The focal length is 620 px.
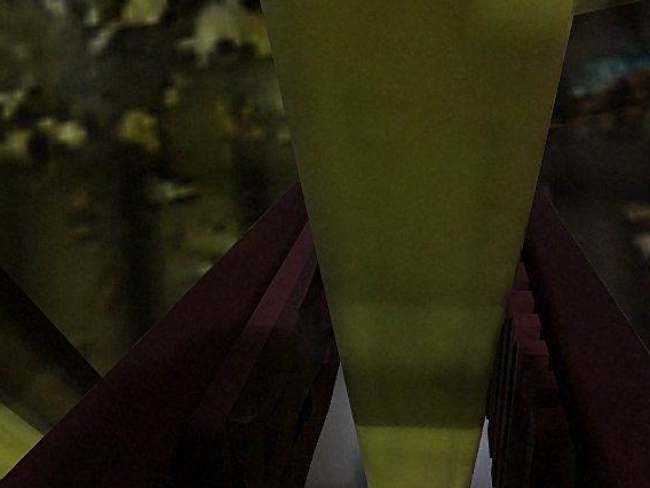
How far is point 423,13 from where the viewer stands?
3.1 cm

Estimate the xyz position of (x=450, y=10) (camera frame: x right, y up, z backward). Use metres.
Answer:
(0.006, 0.012, -0.030)

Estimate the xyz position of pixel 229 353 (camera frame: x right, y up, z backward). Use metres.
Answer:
(-0.006, -0.007, -0.044)

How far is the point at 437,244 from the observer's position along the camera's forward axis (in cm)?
4.6

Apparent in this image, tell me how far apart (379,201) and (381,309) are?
14mm

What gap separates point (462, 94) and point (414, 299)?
0.073 feet

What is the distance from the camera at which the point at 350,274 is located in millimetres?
51

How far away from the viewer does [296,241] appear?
0.201ft

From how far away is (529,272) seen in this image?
58mm

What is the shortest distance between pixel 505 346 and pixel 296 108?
2.8cm

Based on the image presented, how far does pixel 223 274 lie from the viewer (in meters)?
0.05

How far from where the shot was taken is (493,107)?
1.36 inches

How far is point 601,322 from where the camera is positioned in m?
0.04

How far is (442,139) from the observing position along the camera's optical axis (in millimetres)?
37

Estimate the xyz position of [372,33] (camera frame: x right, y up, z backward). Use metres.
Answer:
(0.003, 0.011, -0.032)
